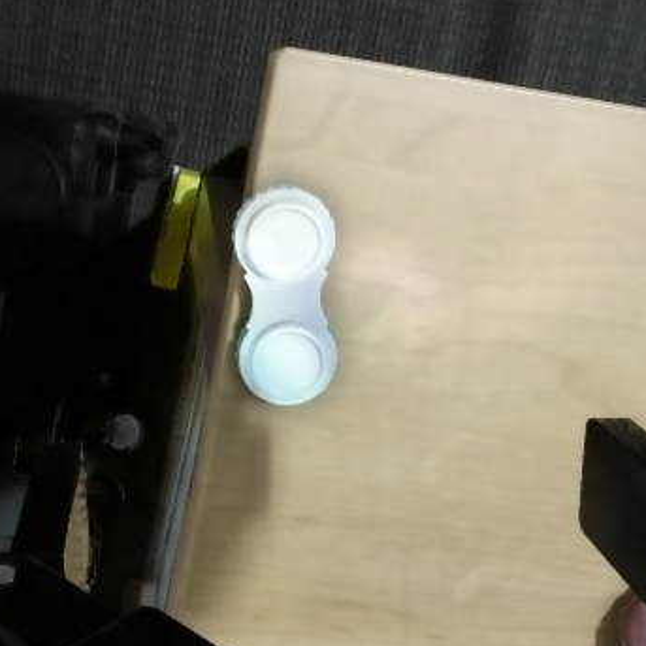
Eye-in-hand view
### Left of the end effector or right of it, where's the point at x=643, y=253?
right

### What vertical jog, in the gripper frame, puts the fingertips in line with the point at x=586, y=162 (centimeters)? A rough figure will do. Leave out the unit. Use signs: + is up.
4

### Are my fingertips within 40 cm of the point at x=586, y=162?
Yes.

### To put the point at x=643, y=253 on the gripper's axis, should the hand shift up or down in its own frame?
up

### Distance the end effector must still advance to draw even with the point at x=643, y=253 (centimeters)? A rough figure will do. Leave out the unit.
12

